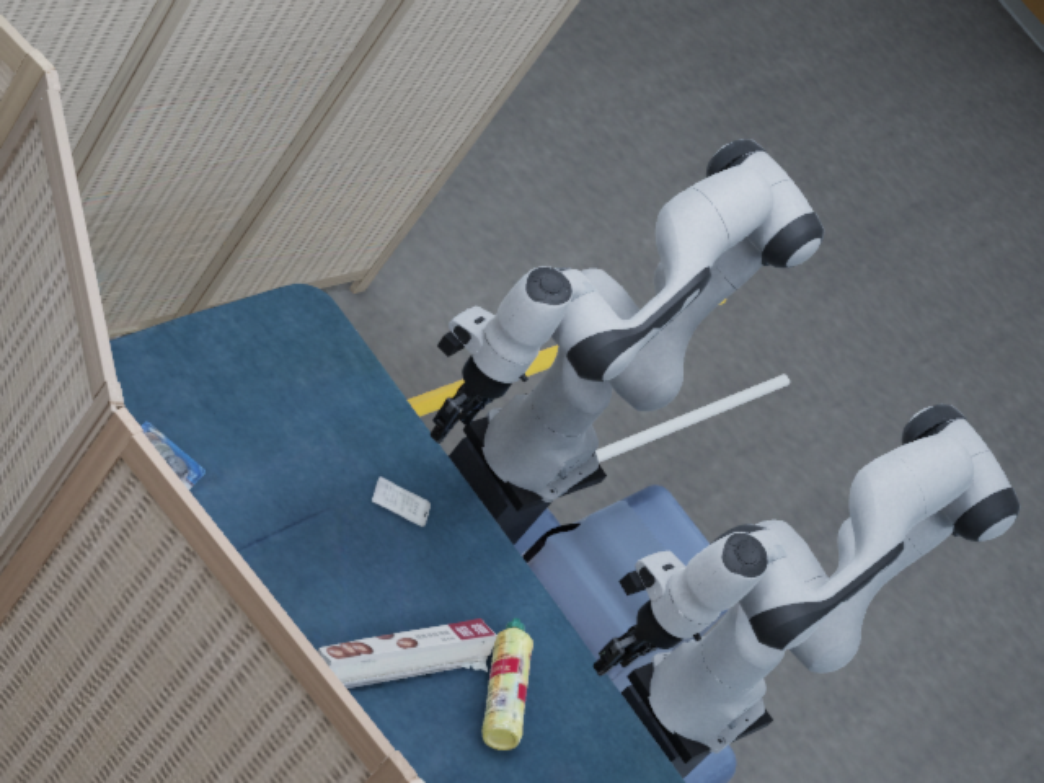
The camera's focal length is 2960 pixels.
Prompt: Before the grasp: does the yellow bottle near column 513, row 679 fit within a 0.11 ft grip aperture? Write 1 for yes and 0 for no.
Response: 0

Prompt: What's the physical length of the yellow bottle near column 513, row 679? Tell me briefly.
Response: Approximately 0.7 ft.

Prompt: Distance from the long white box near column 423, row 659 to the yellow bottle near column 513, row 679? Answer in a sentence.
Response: I'd say 0.5 ft.

